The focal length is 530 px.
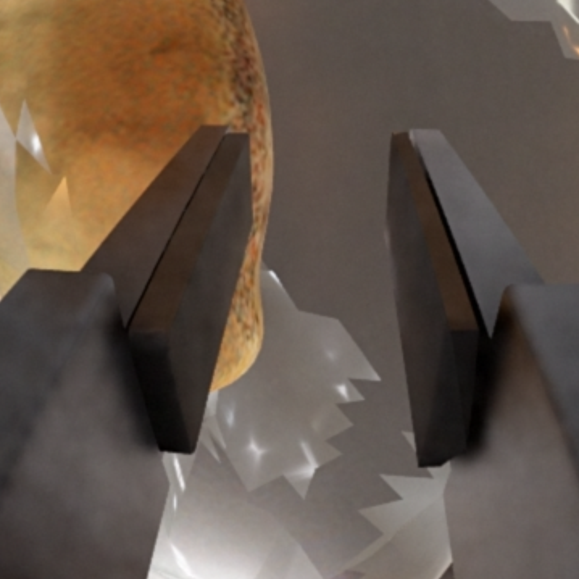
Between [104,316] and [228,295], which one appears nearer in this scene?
[104,316]

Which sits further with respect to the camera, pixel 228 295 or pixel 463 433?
pixel 228 295

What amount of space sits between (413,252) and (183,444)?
0.028m

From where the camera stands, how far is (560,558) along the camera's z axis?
0.021m

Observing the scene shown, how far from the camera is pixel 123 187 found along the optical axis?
0.083m

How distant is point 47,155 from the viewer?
0.268 ft

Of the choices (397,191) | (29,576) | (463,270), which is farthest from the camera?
(397,191)

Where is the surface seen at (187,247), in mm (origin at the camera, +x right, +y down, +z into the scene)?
(-9, -4, 45)

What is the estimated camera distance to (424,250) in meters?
0.045

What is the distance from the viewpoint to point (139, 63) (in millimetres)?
81

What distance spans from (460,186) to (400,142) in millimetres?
13

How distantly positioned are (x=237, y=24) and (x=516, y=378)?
0.085 meters

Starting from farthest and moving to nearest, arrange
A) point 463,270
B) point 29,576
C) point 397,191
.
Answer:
point 397,191
point 463,270
point 29,576

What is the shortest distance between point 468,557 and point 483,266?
2.3cm

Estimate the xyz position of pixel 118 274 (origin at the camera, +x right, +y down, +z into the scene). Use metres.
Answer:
(-0.014, -0.001, 0.041)

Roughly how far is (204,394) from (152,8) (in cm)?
6.9

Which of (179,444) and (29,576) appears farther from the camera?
(179,444)

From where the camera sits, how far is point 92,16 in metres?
0.079

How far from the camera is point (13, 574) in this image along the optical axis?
0.020m

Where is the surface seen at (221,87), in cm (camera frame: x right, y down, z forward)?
(-1.2, -3.4, 8.7)

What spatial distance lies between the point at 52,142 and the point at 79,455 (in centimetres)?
6.8

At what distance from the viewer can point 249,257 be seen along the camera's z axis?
0.097 meters

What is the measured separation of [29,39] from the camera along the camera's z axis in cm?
8.0
